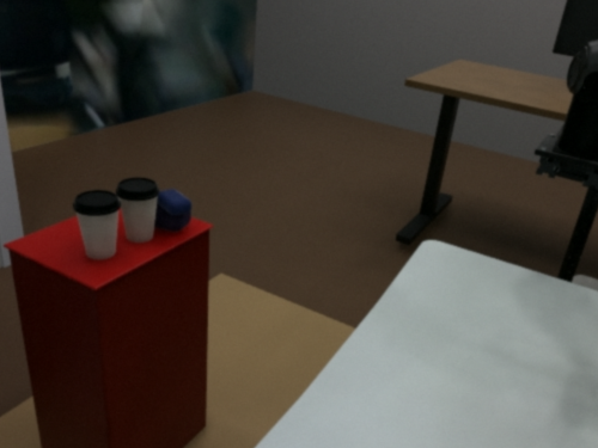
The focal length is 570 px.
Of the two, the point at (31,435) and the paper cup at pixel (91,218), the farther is the point at (31,435).
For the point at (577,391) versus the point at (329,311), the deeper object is the point at (329,311).
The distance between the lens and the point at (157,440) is 4.4 ft.
